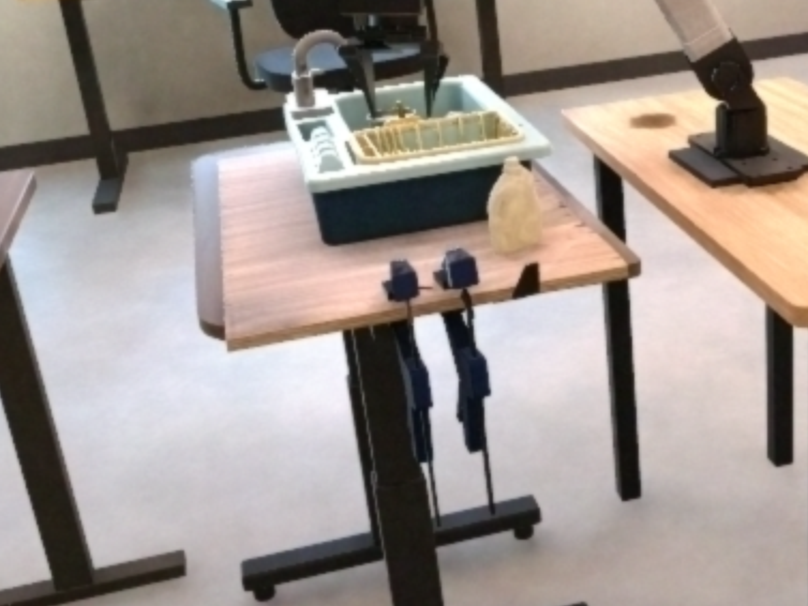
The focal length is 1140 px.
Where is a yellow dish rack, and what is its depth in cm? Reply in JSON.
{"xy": [367, 157], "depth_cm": 120.6}
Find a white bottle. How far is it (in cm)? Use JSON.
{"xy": [517, 228], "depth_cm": 115.3}
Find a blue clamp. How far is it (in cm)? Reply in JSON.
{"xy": [451, 273], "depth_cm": 103.7}
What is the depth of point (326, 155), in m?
1.191
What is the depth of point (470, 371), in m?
1.069
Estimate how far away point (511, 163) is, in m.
1.137
